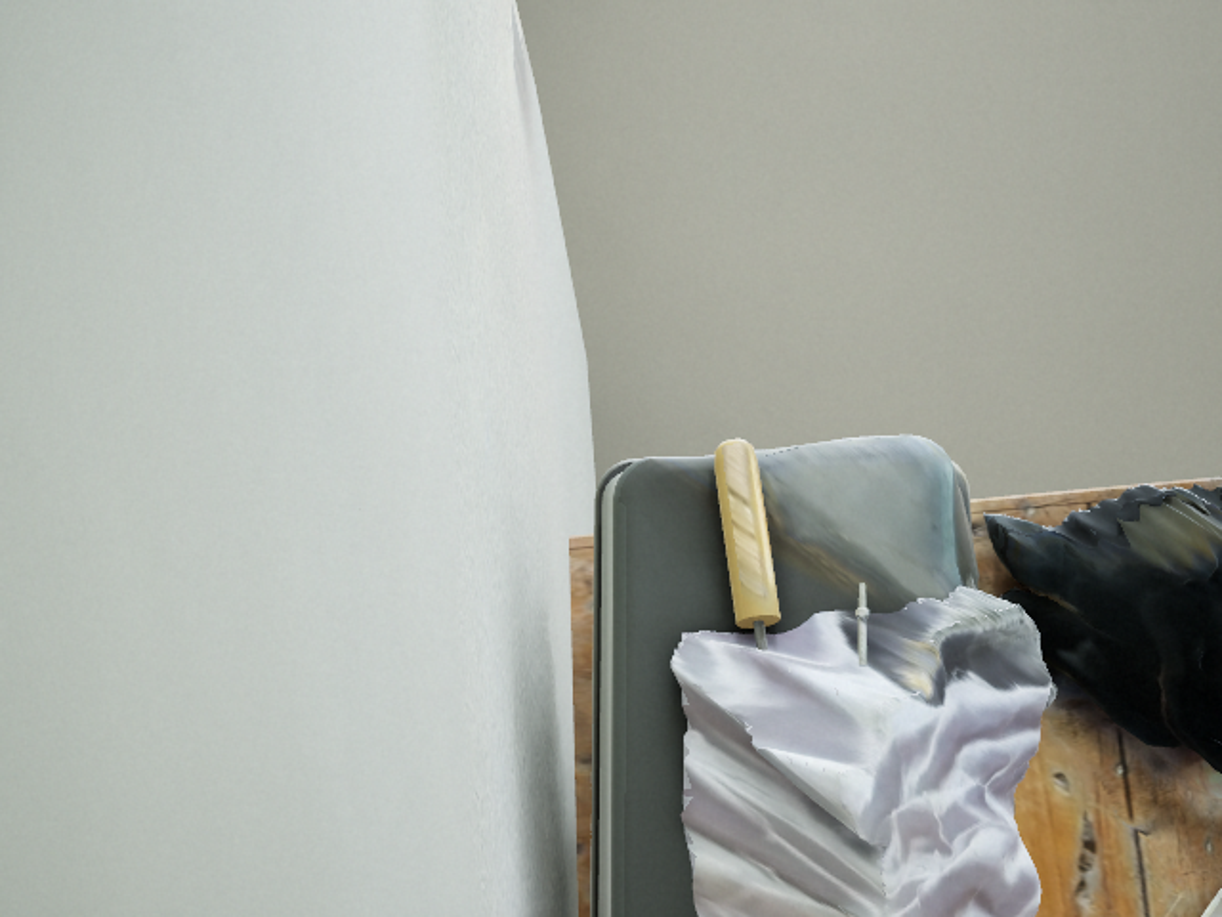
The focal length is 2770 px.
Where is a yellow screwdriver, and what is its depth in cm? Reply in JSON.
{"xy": [741, 514], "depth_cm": 125.5}
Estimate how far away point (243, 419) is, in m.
0.632
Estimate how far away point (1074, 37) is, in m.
2.301
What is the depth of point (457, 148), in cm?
126.9
